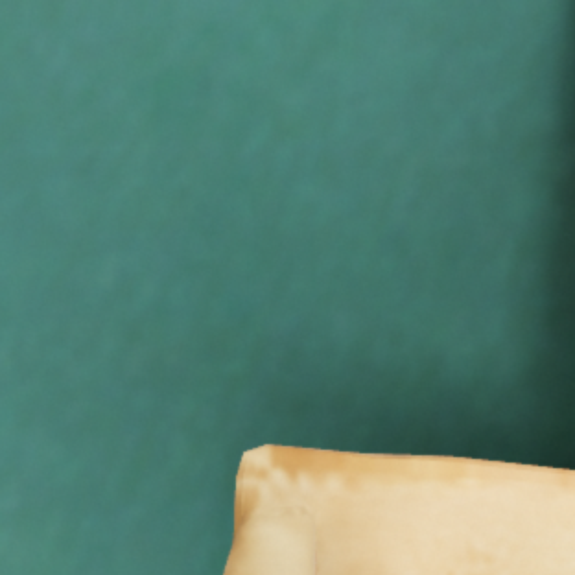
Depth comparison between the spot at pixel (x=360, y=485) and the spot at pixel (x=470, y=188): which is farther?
The spot at pixel (x=470, y=188).
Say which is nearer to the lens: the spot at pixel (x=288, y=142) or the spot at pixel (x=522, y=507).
The spot at pixel (x=522, y=507).
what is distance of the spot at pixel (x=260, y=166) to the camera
About 201 mm.
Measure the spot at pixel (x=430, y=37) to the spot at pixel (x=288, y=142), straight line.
About 28 mm.
